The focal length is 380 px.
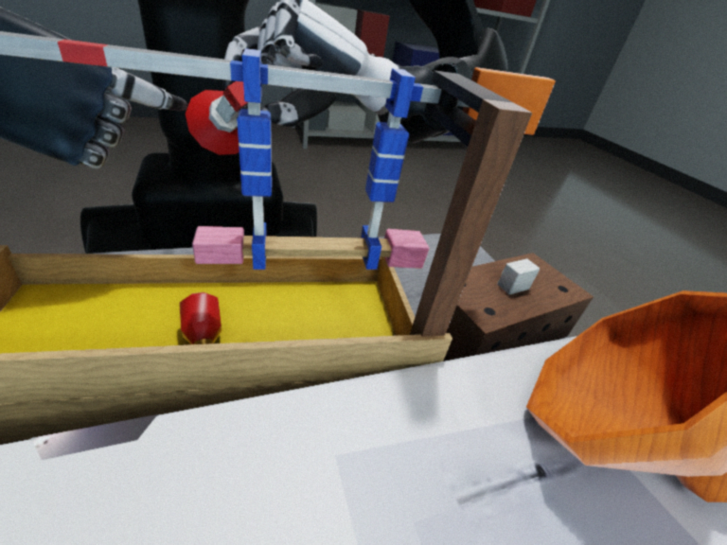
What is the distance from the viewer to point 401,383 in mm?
230

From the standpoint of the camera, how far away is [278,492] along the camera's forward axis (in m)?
0.17

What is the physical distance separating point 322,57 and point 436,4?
0.29 metres

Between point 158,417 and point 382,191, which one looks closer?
point 158,417

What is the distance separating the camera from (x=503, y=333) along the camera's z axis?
0.948ft

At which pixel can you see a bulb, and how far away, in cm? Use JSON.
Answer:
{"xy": [197, 321], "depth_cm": 27.6}

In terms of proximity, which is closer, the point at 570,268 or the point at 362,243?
the point at 362,243

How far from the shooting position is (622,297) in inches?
66.83

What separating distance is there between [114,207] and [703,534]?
82.6 cm

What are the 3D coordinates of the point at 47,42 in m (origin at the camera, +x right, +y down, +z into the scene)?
(-0.140, -0.102, 0.167)

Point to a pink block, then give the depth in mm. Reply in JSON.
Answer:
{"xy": [415, 247], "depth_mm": 269}

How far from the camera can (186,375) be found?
0.696 ft

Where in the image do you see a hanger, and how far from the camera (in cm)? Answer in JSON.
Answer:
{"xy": [388, 171], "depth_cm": 23.1}

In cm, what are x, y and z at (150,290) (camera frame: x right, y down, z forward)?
(-18.7, 1.6, 33.1)

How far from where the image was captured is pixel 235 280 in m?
0.35

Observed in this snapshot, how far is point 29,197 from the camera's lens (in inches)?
65.06

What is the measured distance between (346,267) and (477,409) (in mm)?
191

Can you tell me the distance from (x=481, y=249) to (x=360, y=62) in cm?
26.7

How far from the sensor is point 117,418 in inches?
8.81

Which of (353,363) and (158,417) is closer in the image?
(158,417)

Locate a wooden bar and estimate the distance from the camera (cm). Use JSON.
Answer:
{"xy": [221, 238], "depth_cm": 24.2}
